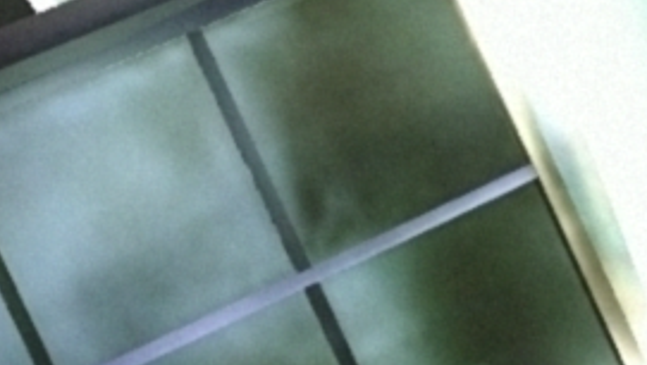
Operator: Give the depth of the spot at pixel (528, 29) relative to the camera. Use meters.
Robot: 2.11
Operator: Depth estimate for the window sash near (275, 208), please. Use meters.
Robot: 2.02
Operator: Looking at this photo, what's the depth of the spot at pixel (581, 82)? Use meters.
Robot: 2.10
